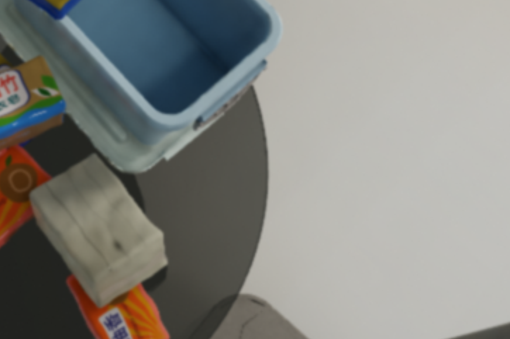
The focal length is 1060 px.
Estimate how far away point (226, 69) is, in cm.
122.6
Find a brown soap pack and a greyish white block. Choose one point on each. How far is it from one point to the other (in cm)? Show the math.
Brown soap pack: pixel (0, 103), depth ≈ 107.5 cm
Greyish white block: pixel (83, 197), depth ≈ 108.4 cm
Difference in the image plane ≈ 12.9 cm
Depth difference = 108.4 - 107.5 = 0.9 cm
Distance = sqrt(difference in the image plane^2 + depth difference^2) = sqrt(12.9^2 + 0.9^2) = 12.9 cm
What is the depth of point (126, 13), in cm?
123.9
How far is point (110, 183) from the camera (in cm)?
109.6
